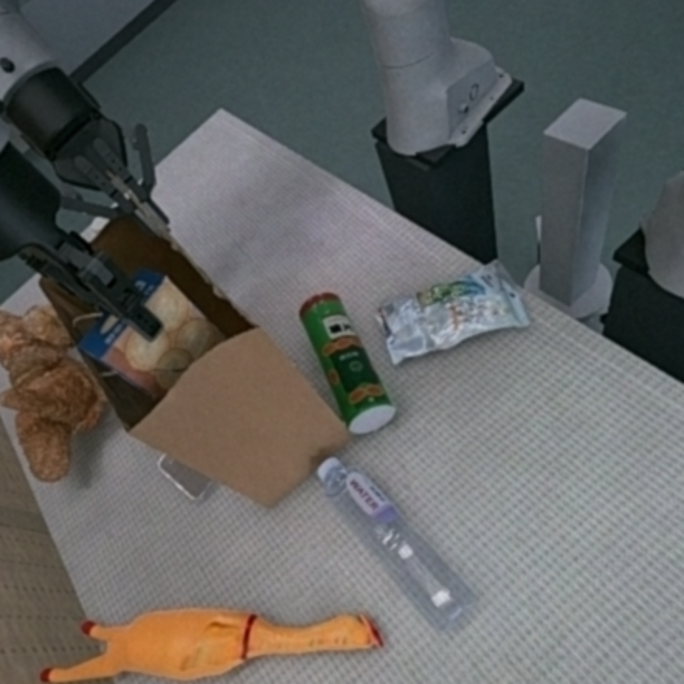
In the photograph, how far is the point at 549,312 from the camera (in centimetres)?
64.8

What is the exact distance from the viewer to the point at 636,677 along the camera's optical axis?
1.380 ft

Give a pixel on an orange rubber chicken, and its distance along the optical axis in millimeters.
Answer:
(185, 658), 495 millimeters

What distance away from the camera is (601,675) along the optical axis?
0.429 metres

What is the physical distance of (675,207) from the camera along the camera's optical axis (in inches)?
22.06

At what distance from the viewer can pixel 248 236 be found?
933 millimetres

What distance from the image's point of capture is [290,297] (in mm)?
818

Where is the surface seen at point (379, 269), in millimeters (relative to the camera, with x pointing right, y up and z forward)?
(58, 110, 785)

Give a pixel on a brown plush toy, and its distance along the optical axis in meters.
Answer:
(41,345), 0.841 meters

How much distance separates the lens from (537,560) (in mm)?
497

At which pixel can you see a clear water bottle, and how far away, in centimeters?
(425, 585), 46.8 centimeters

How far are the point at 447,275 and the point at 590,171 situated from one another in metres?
0.266

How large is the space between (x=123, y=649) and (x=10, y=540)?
45.1 centimetres

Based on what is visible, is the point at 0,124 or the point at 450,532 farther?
the point at 450,532

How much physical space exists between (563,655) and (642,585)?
0.342 ft

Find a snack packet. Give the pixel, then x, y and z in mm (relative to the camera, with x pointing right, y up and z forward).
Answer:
(453, 307), at (151, 43, 671)

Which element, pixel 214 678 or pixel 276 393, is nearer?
pixel 276 393

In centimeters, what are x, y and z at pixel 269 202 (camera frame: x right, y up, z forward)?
(-14.1, 26.0, 96.4)

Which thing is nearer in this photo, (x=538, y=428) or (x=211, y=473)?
(x=211, y=473)

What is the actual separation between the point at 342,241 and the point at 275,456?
1.374 ft

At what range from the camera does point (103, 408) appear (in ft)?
2.729
